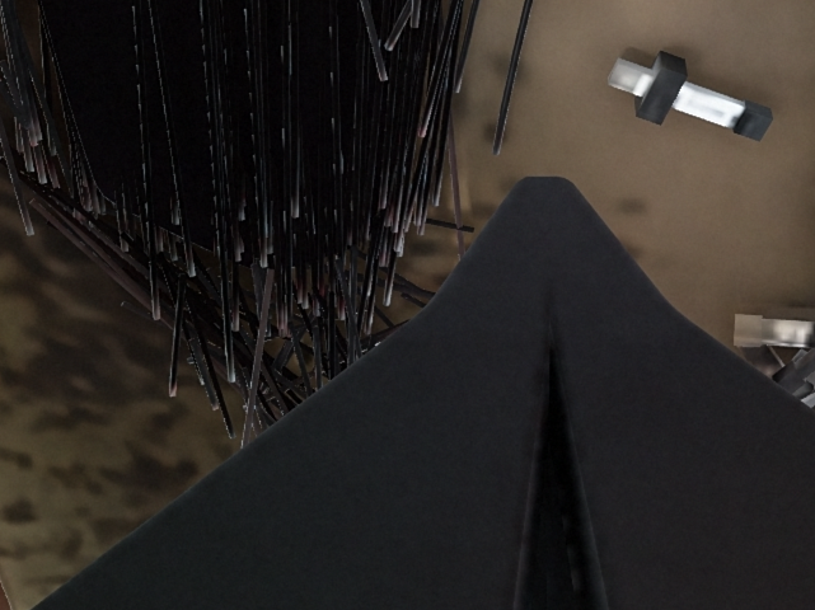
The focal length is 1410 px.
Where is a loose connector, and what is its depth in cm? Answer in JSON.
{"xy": [732, 113], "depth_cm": 16.4}
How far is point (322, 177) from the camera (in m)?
0.168
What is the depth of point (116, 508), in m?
0.209
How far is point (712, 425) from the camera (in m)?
0.066
